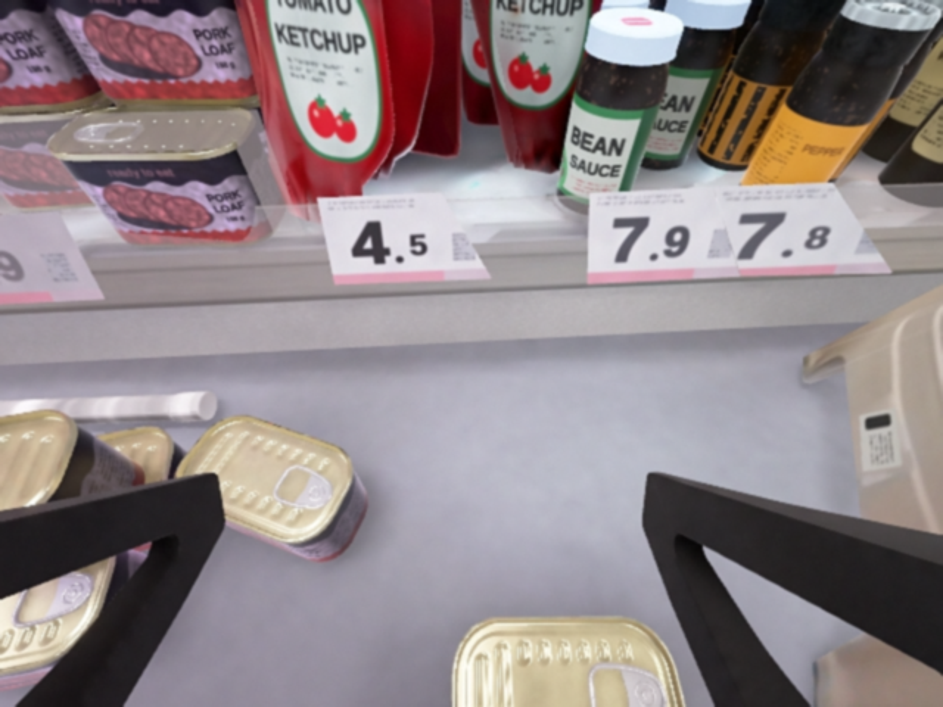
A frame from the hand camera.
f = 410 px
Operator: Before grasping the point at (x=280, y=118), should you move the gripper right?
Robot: no
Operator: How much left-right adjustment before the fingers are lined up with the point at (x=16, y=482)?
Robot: left 18.3 centimeters
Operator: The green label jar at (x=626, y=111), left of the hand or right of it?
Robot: right
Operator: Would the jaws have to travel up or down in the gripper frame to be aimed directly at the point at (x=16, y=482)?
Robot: down
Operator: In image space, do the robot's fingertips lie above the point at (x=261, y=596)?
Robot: yes
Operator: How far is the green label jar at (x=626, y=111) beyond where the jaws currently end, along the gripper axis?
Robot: around 15.8 centimeters
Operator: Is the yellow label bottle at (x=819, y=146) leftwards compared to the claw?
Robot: no
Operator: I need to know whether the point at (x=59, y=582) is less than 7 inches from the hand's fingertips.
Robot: no
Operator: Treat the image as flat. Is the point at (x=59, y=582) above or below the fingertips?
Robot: below
